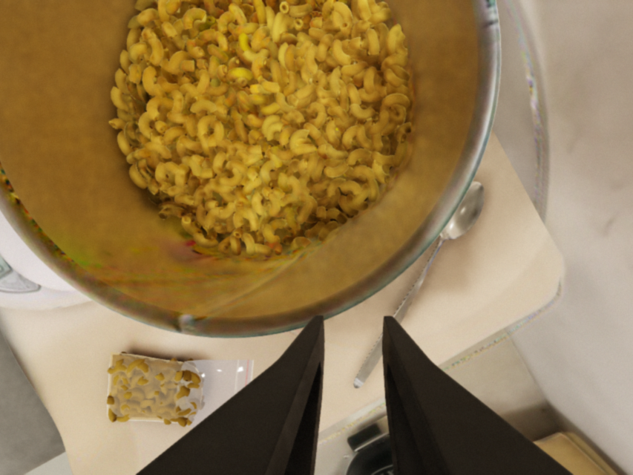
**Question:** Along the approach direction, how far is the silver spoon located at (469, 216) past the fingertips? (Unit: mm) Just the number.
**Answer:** 135

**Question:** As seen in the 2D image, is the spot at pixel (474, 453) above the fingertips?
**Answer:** no

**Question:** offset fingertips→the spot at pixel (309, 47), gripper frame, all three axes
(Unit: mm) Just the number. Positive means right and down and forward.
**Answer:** [-26, -87, +130]

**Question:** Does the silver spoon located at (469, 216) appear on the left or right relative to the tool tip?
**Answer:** right

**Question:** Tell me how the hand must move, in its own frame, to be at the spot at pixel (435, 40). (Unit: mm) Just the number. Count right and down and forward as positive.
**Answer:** [+37, -89, +95]

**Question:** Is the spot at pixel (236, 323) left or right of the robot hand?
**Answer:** left

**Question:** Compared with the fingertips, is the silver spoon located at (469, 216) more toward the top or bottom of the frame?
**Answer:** top

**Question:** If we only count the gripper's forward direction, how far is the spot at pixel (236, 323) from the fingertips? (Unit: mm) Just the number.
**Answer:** 14

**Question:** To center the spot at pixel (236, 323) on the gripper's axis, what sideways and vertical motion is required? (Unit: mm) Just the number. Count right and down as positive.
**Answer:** [-46, +11]

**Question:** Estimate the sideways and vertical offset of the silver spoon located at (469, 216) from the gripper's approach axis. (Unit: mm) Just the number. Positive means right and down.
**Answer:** [+83, +16]

